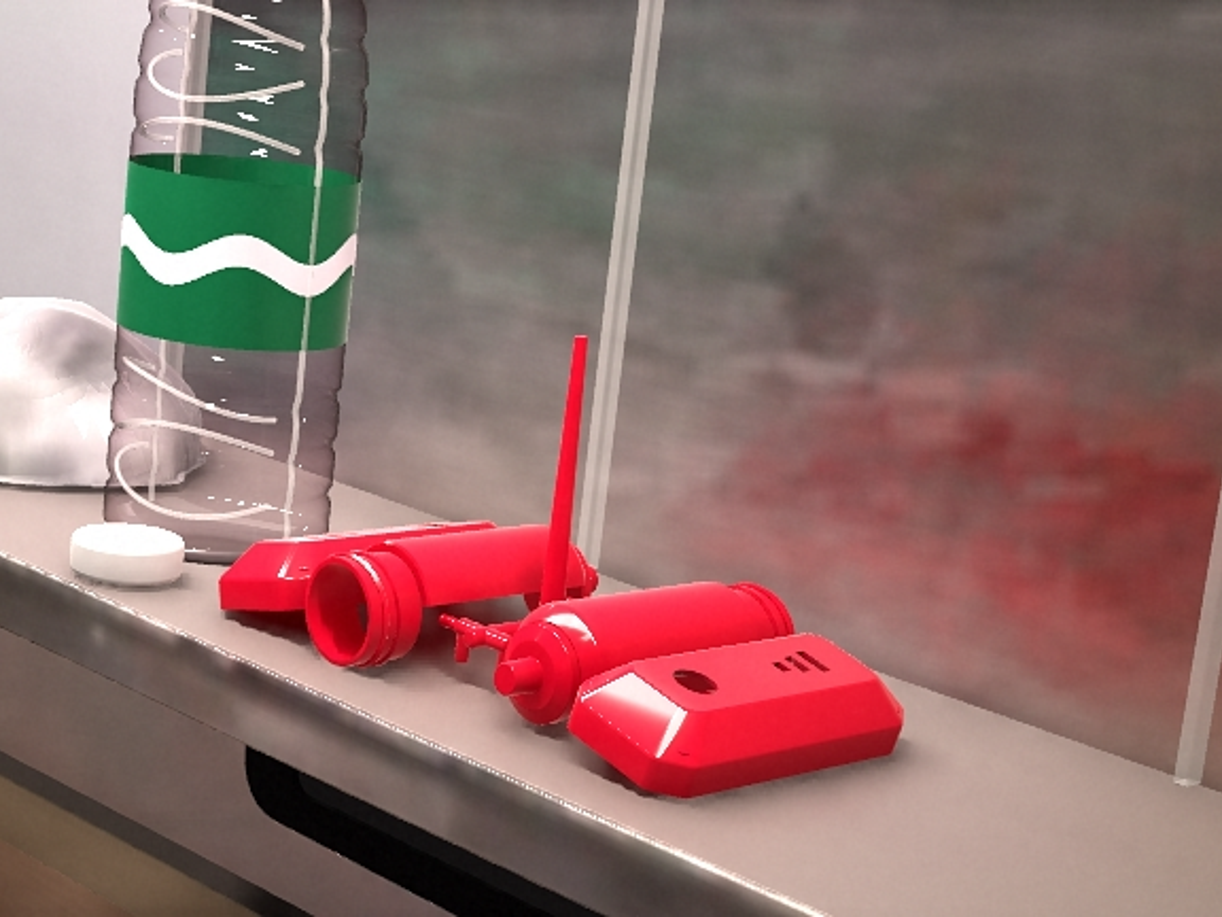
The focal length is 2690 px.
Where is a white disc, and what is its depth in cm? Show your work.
Position in the image: (105, 563)
Opposite edges: (70, 555), (184, 555)
Size in the image = 184 - 70 = 114 px
Physical size ≈ 3.2 cm
Depth = focal length * physical size / size in the image = 2690 * 3.2 / 114 = 75.5 cm
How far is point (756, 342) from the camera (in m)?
0.779
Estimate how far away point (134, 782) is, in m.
1.102
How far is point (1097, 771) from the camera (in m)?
0.682
